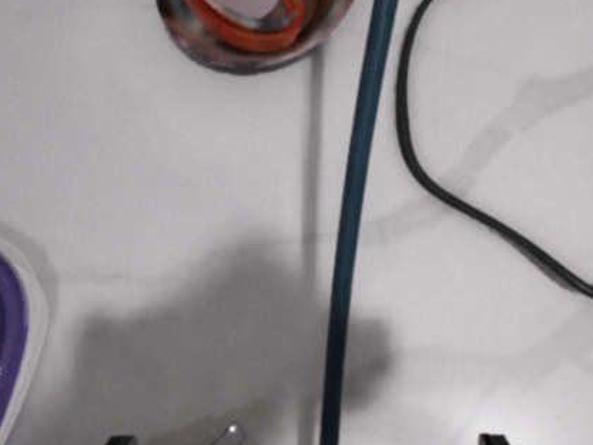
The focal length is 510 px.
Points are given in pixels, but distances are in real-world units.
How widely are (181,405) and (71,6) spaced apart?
0.928ft

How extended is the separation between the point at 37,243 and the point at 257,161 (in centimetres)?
14.6

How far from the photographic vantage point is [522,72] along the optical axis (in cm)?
30.7

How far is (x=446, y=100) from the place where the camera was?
1.019 ft

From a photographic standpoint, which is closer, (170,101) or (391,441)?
(391,441)

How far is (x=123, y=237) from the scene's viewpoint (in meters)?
0.32

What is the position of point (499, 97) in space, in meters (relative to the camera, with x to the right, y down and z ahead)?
(0.126, -0.078, 0.306)

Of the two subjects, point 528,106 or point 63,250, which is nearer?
point 528,106

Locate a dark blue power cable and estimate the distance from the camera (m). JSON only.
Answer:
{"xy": [379, 16], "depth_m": 0.173}

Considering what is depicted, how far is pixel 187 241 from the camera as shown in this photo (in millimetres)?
316

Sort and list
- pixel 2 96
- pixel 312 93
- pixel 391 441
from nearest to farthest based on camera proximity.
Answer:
1. pixel 391 441
2. pixel 312 93
3. pixel 2 96

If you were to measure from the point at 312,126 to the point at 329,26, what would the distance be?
61 millimetres

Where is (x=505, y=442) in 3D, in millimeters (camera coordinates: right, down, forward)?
(49, 52, 119)

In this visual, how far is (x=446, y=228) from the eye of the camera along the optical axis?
0.964 feet

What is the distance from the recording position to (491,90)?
0.31 meters

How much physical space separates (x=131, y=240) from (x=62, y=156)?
78mm

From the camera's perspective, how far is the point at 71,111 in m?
0.35

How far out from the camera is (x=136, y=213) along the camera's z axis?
0.33 metres

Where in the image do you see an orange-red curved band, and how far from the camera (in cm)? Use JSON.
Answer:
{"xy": [244, 29], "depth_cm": 30.8}
